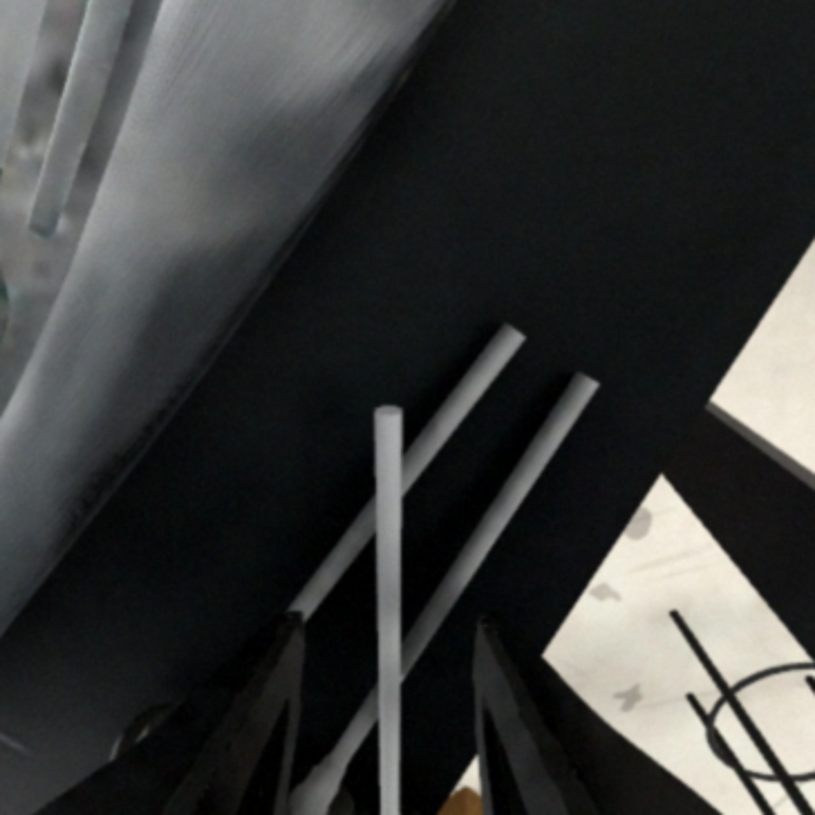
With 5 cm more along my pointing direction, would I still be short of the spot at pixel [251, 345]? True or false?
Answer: false
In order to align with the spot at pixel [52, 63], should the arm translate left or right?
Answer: left
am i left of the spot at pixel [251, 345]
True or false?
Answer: false
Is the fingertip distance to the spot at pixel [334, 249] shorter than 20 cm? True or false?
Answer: true
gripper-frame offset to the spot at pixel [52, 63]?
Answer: left by 4.6 cm / up by 9.4 cm / forward by 1.5 cm
